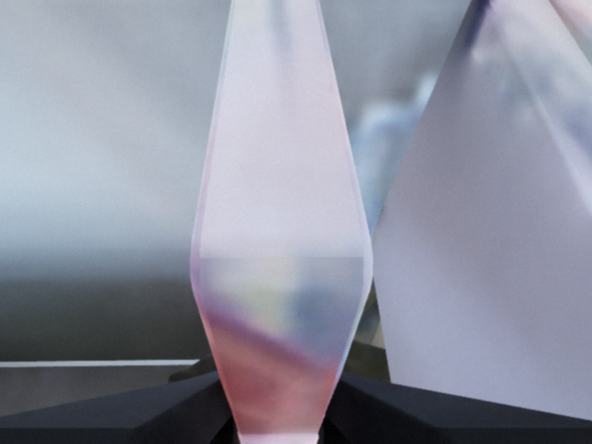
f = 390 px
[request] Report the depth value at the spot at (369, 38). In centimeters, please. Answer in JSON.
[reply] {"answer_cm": 32.2}
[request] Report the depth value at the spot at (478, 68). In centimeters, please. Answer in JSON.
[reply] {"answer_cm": 14.4}
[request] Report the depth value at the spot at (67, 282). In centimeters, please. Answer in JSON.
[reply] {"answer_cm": 53.6}
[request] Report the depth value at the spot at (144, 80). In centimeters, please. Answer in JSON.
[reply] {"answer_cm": 33.4}
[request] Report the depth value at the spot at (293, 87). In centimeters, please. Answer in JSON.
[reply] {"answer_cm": 7.2}
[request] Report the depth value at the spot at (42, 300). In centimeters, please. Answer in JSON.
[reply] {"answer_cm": 56.4}
